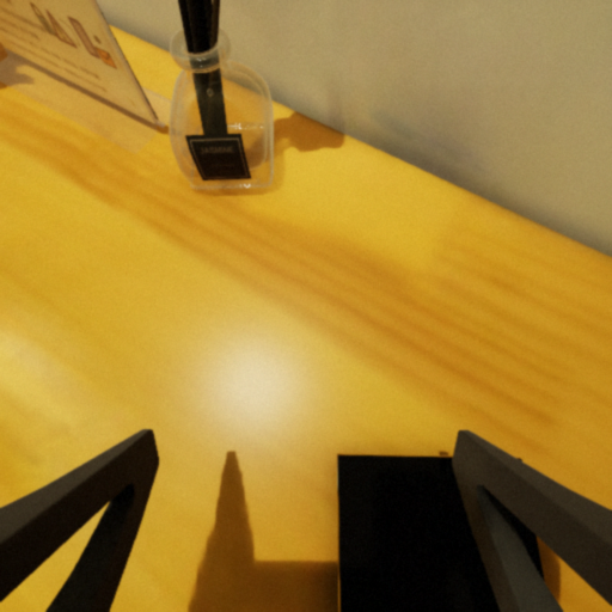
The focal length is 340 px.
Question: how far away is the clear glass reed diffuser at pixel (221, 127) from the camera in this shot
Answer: 17.2 cm

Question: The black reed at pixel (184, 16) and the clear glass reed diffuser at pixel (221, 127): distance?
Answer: 4.5 cm

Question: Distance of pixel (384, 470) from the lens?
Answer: 14.5 cm

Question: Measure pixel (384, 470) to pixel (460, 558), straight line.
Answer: 4.2 cm

